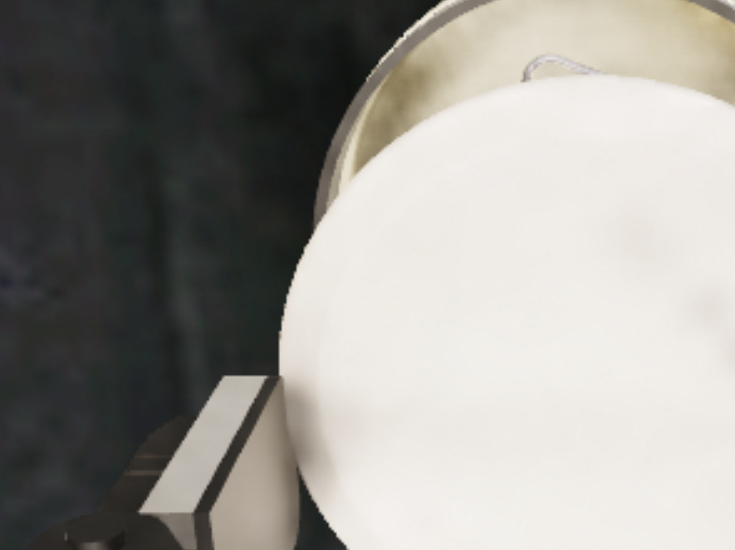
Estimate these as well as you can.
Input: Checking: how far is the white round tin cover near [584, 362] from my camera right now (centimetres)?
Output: 14.9 centimetres
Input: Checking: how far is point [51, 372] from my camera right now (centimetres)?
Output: 21.3 centimetres
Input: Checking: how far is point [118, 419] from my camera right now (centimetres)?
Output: 21.4 centimetres
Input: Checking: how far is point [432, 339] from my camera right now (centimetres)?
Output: 15.1 centimetres
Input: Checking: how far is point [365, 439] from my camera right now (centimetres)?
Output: 15.7 centimetres
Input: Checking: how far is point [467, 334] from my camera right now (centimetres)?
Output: 15.1 centimetres
